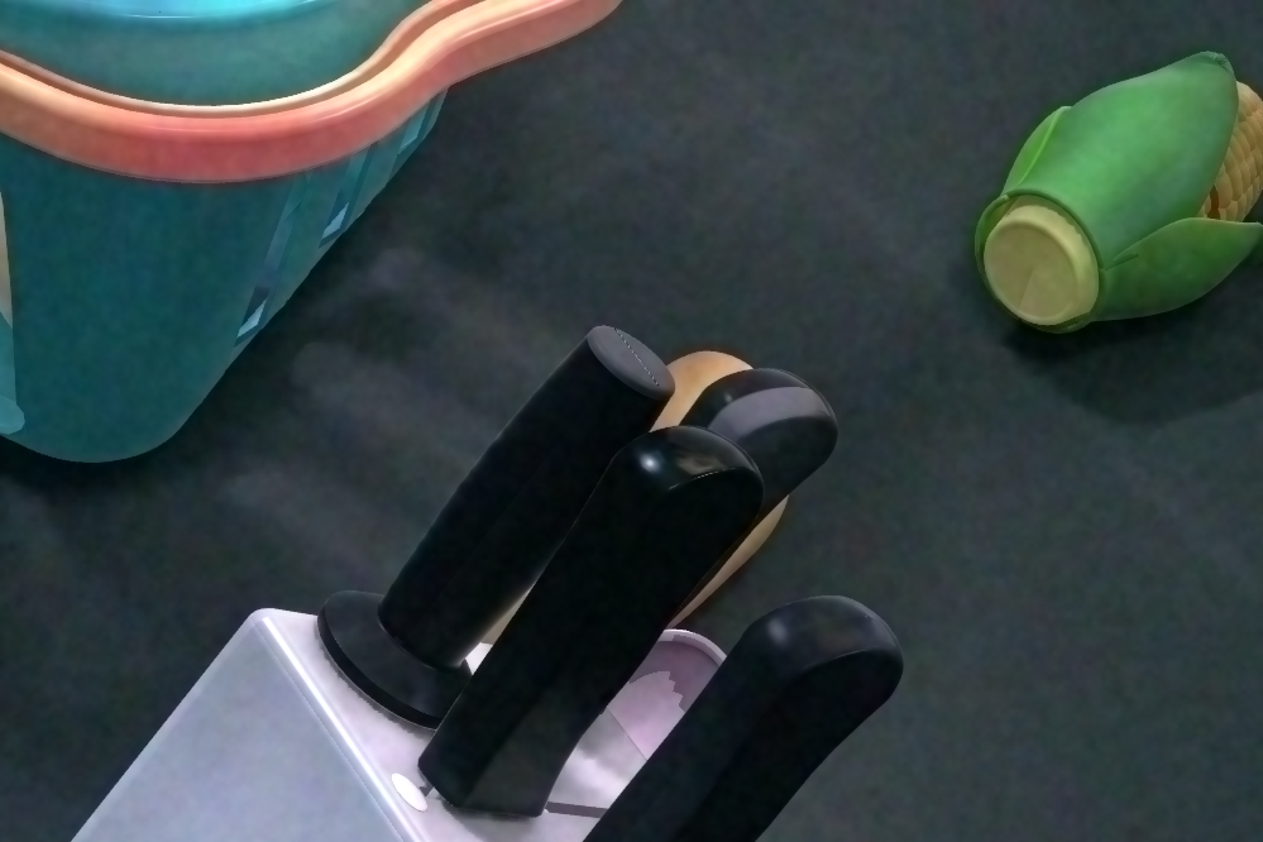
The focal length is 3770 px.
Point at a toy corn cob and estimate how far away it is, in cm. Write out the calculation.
Location: (1103, 230)
Edge pixels: (1088, 96), (1166, 310)
Apparent span = sqrt((1166 - 1088)^2 + (310 - 96)^2) = 228 px
Real span ≈ 4.4 cm
Distance from the camera = focal length * real span / apparent span = 3770 * 4.4 / 228 = 72.8 cm
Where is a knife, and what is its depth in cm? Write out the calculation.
Location: (592, 579)
Edge pixels: (457, 809), (722, 435)
Apparent span = sqrt((722 - 457)^2 + (809 - 435)^2) = 458 px
Real span ≈ 5.7 cm
Distance from the camera = focal length * real span / apparent span = 3770 * 5.7 / 458 = 46.9 cm
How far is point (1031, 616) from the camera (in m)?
0.691
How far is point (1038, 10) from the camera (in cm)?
81.7
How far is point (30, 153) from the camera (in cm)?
60.0
